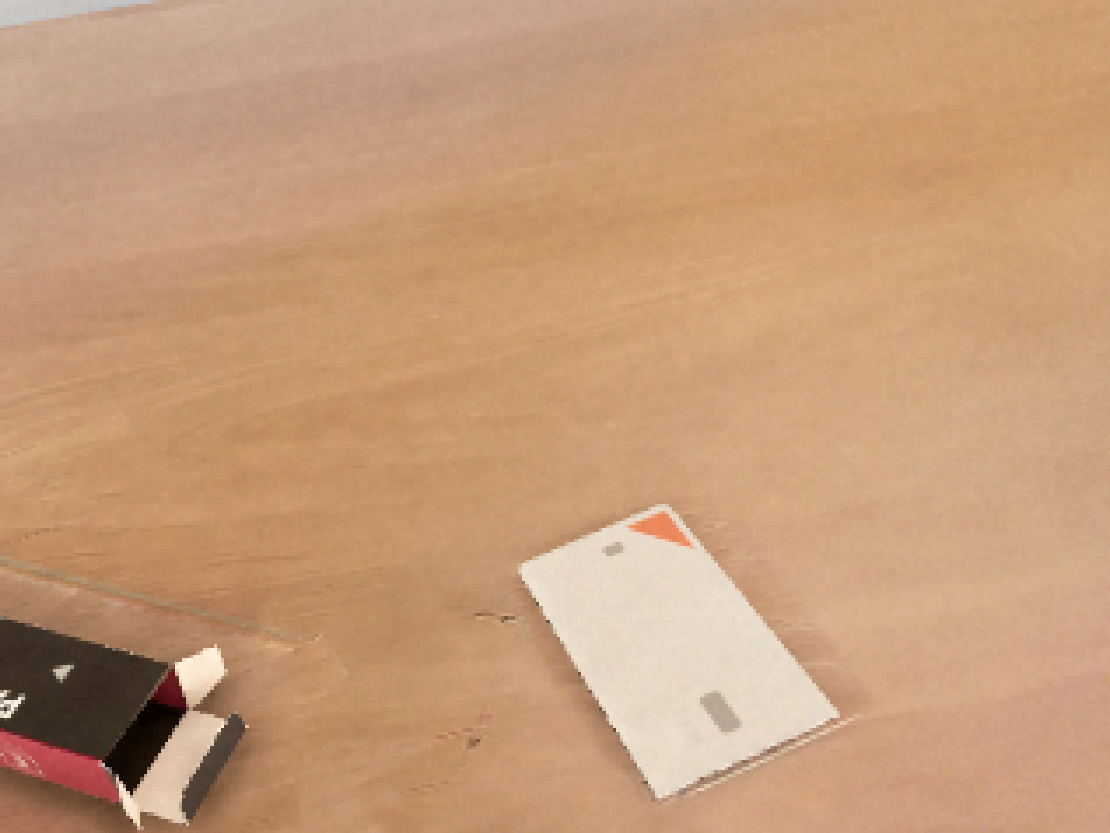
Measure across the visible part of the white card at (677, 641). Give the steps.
Actual size ~ 5.3 cm
Opposite edges: (591, 694), (745, 601)
Size in the image = sqrt((745 - 591)**2 + (694 - 601)**2) = 180 px
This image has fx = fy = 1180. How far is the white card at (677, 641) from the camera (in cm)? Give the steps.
Distance = focal length * actual size / size in the image = 1180 * 5.3 / 180 = 34.7 cm
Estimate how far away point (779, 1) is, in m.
0.591
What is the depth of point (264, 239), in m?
0.491
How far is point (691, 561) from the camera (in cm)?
34.6
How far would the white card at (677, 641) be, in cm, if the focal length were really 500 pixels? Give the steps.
Distance = focal length * actual size / size in the image = 500 * 5.3 / 180 = 14.7 cm
